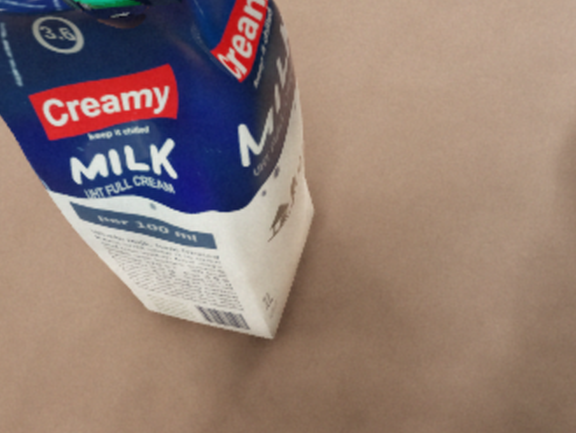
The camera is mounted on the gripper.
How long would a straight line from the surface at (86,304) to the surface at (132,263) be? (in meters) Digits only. 0.085
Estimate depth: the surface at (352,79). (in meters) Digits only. 0.409
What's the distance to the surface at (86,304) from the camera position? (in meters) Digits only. 0.362
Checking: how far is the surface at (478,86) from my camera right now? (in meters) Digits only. 0.389
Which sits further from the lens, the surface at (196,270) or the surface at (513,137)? surface at (513,137)
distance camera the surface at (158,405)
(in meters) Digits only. 0.324
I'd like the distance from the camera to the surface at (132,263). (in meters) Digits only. 0.293
